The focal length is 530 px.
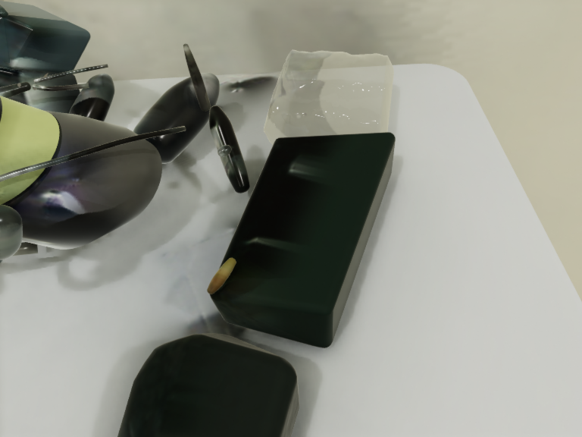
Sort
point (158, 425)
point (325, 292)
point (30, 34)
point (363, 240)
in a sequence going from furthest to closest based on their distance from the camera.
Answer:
point (30, 34) > point (363, 240) > point (325, 292) > point (158, 425)

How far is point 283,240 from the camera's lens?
0.24 metres

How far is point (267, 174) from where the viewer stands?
0.27 meters

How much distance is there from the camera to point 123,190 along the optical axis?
0.24m

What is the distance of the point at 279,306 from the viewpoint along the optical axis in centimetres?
21.6

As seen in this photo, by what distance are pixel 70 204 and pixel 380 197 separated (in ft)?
0.50

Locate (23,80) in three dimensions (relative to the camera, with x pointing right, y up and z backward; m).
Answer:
(-0.137, 0.071, -0.282)

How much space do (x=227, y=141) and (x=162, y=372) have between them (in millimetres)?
125

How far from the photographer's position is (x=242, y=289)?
220 mm

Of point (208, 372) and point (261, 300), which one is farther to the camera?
point (261, 300)

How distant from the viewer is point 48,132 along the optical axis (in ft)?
0.72

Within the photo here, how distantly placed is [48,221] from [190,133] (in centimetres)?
10.6

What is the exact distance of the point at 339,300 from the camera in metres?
0.23

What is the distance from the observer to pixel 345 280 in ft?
0.75

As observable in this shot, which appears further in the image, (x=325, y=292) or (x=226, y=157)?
(x=226, y=157)

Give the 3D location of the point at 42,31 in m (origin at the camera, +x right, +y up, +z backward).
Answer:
(-0.126, 0.095, -0.279)

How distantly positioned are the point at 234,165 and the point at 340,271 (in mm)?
88
